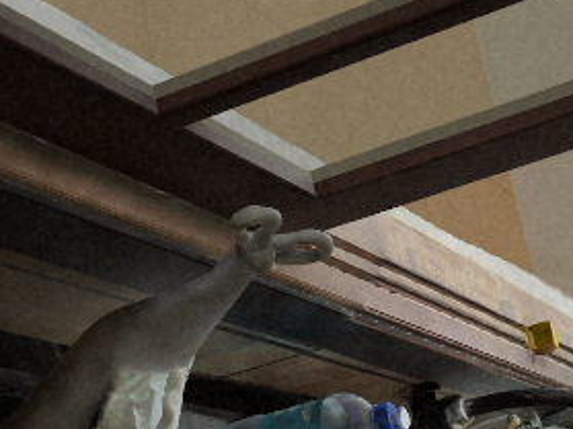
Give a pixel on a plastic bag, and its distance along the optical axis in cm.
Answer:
[118, 393], 97.6 cm

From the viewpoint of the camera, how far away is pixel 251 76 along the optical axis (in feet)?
2.688

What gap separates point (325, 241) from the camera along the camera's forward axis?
3.231 feet

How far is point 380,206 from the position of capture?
3.483 feet

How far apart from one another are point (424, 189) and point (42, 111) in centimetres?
33.2

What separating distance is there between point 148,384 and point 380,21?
32.2 centimetres

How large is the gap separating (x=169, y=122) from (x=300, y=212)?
0.213 m

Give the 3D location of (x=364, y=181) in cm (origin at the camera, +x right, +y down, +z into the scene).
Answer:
(5.2, -2.2, 100.9)

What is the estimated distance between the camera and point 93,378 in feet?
3.208

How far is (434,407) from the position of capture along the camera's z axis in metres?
1.512

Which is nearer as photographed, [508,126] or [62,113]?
[62,113]

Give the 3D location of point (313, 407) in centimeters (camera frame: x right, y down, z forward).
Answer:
(2.1, 15.0, 117.1)

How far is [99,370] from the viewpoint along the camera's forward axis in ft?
3.203

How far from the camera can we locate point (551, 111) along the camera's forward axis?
961 millimetres

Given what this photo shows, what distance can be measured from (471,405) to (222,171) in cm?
64.3

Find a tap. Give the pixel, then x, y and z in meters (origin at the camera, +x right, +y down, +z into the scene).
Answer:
(424,401), at (0.139, 0.189, 1.517)

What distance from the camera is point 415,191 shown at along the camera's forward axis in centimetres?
104.6
